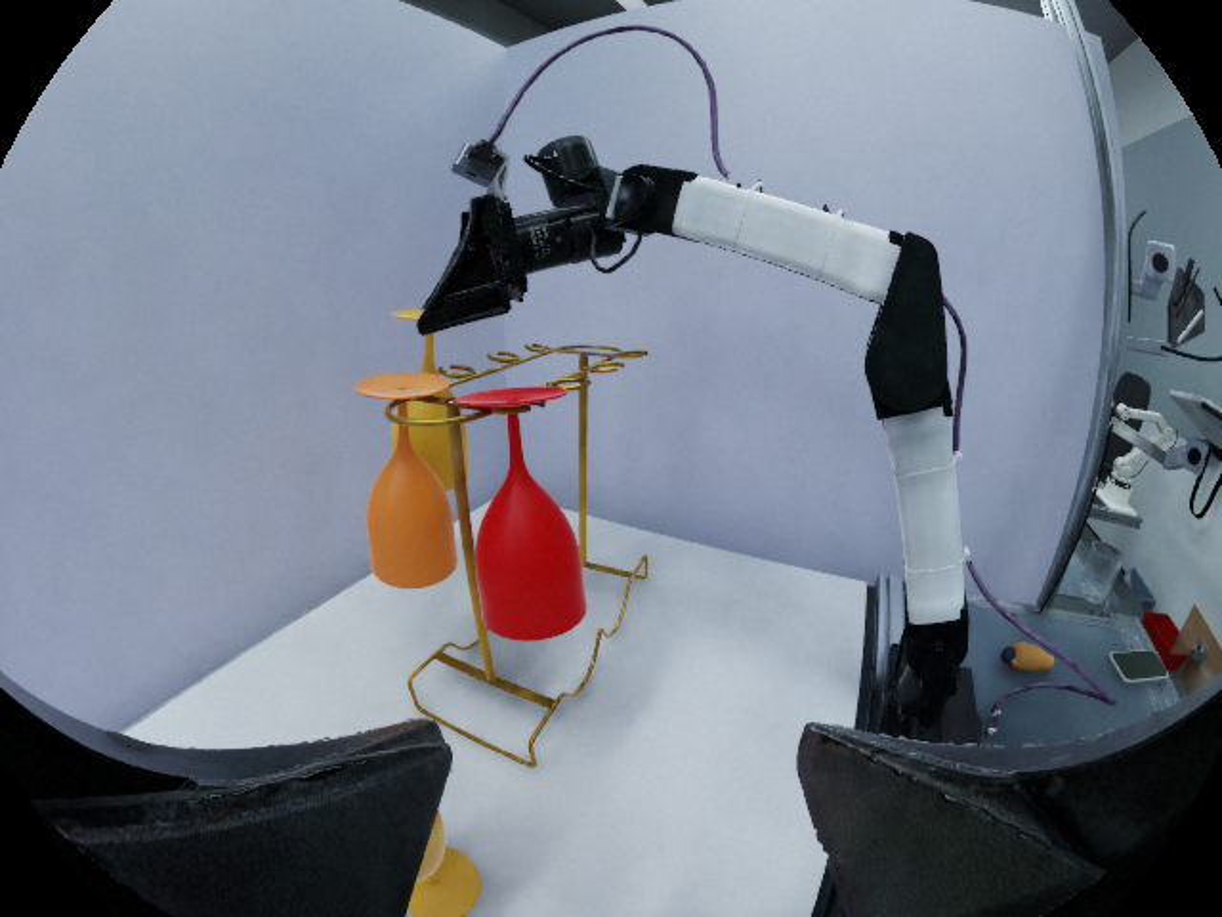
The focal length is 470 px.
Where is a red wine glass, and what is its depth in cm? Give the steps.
Position in the image: (524, 606)
Edge pixels: (477, 533), (568, 521)
Apparent size = √((568 − 477)² + (533 − 521)²) = 92 px
True size ≈ 6.4 cm
Distance = focal length × true size ÷ apparent size = 470 × 6.4 ÷ 92 = 32.7 cm
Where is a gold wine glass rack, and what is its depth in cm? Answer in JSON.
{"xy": [455, 421], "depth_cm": 27.7}
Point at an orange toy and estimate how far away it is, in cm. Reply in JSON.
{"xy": [1020, 650], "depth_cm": 40.3}
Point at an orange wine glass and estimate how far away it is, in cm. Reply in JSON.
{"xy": [415, 535], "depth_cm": 34.4}
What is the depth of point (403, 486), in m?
0.339
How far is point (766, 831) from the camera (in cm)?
29.9
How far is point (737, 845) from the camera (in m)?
0.290
